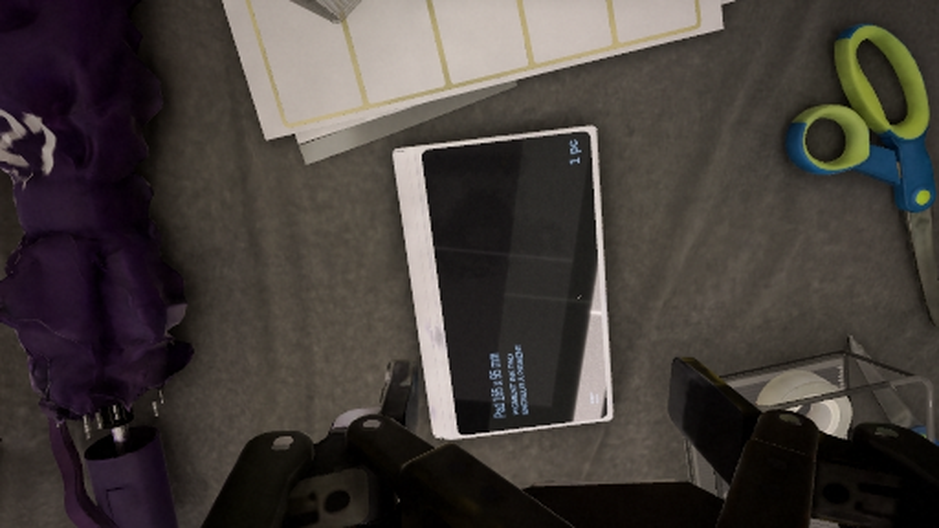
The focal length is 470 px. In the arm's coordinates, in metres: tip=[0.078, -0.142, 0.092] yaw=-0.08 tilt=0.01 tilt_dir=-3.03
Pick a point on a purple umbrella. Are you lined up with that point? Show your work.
Purple umbrella: at (77, 279)
Going straight down, the gripper lands at: (503, 285)
Offset right in the image ≈ -0.228 m
Offset up in the image ≈ 0.010 m
Image right, in the arm's axes = (cos(yaw), sin(yaw)) = (cos(-0.08), sin(-0.08)) = (0.997, -0.080)
Image up, in the arm's axes = (-sin(yaw), cos(yaw)) = (0.080, 0.997)
Move = offset right × image right + offset up × image up = -0.228 × (0.997, -0.080) + 0.010 × (0.080, 0.997) = (-0.227, 0.028) m
New position = tip + move = (0.078, -0.142) + (-0.227, 0.028) = (-0.149, -0.114) m
Length of the move = √((-0.227)² + 0.028²) = 0.229 m
Lined up (within 0.02 m)? 0.229 ≥ 0.02, so no
